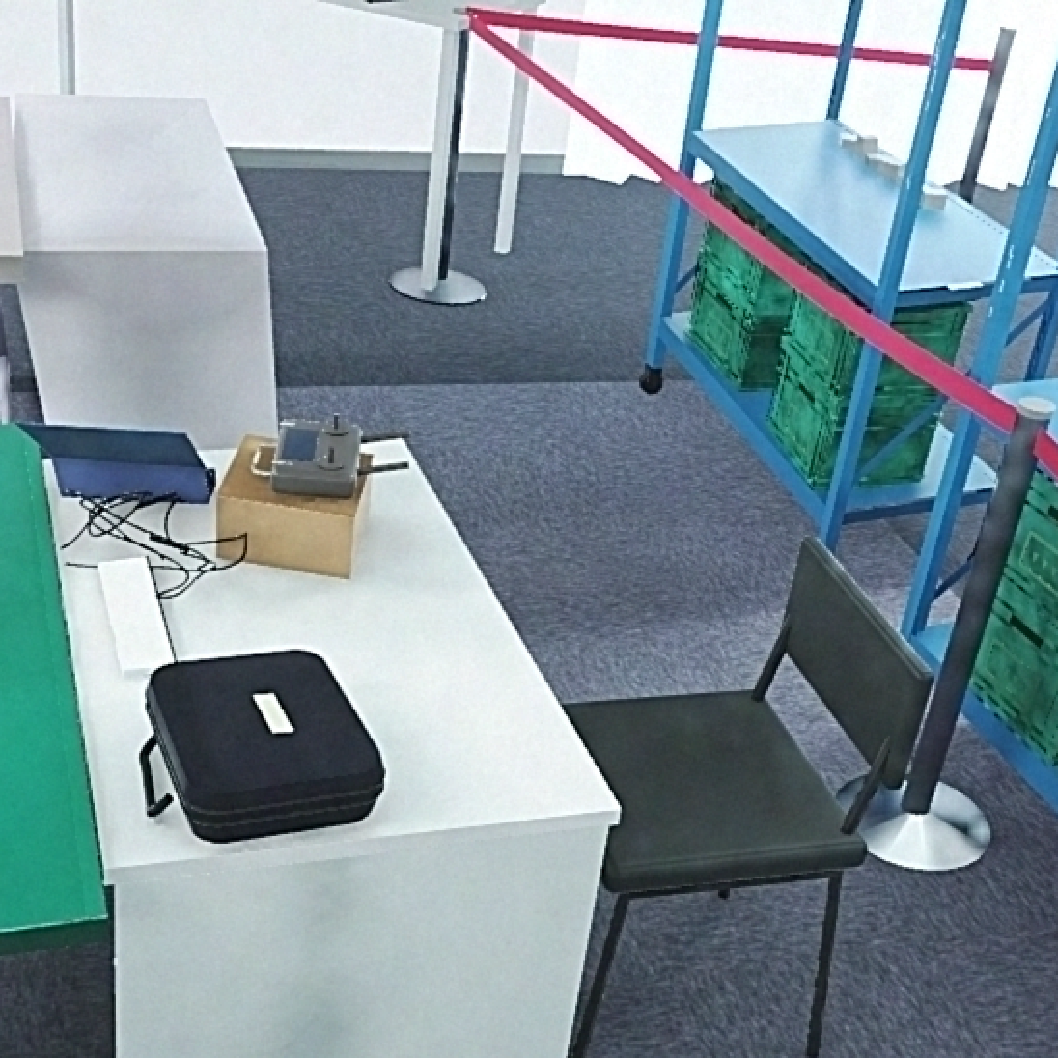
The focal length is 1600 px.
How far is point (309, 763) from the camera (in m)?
1.832
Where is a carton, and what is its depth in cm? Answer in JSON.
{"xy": [317, 531], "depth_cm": 232.9}
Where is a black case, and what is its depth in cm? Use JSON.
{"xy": [228, 724], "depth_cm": 187.5}
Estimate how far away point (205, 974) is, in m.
1.908
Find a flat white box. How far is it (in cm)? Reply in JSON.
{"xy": [128, 605], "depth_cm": 222.4}
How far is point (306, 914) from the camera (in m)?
1.905
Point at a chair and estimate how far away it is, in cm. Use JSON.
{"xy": [672, 761], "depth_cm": 249.7}
